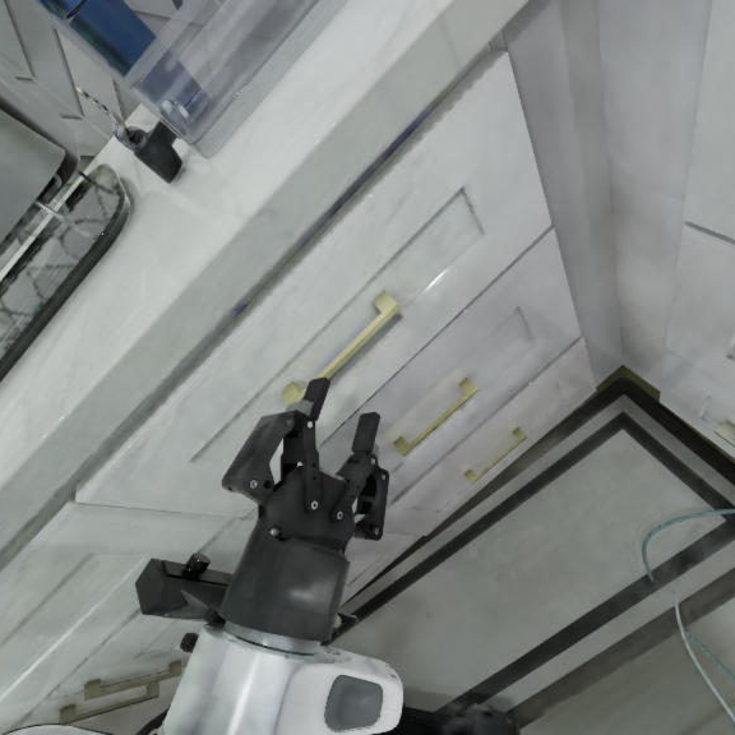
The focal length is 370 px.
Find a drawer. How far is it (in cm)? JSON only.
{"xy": [475, 157], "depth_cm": 32.0}
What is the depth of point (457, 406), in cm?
53.6
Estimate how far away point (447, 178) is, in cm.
31.9
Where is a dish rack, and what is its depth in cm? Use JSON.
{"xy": [1, 166], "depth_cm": 30.4}
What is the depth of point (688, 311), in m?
0.449
